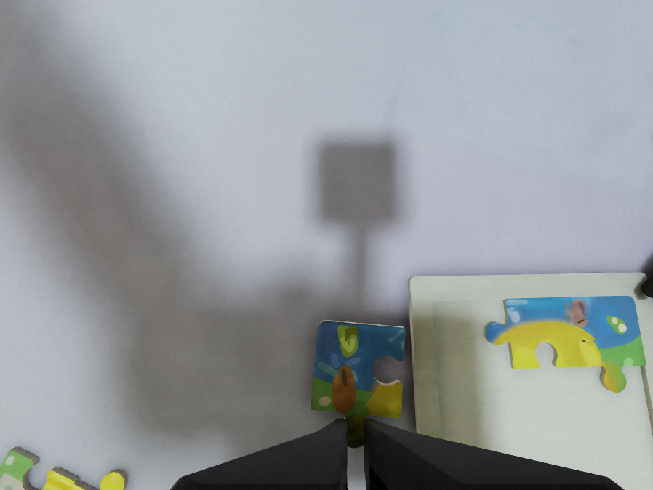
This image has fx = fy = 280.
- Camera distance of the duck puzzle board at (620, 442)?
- 11.5 centimeters
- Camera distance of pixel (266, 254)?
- 12.9 centimeters
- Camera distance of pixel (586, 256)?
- 12.6 centimeters
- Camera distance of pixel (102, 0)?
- 14.6 centimeters
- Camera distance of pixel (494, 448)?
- 11.5 centimeters
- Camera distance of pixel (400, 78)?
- 13.8 centimeters
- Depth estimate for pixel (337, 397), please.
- 9.5 centimeters
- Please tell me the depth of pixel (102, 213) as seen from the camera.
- 13.2 centimeters
